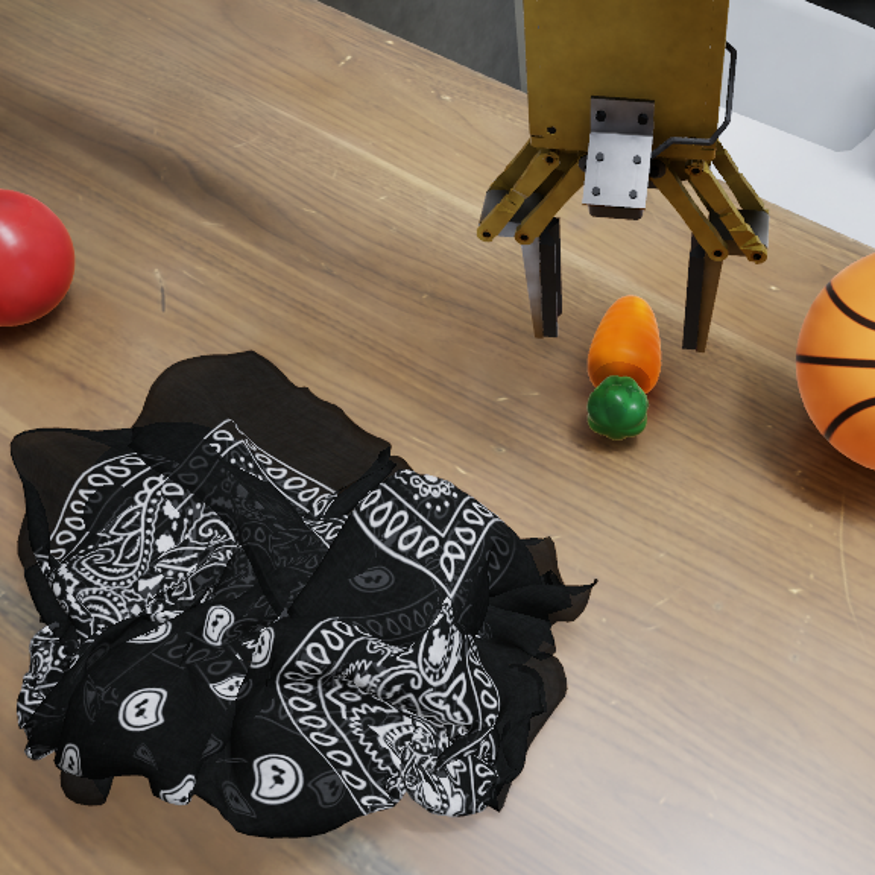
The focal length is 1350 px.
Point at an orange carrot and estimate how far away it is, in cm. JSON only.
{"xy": [628, 368], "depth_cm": 71.9}
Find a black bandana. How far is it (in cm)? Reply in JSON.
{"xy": [262, 644], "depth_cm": 58.7}
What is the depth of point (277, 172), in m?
0.873
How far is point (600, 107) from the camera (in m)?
0.574
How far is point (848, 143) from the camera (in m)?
1.084
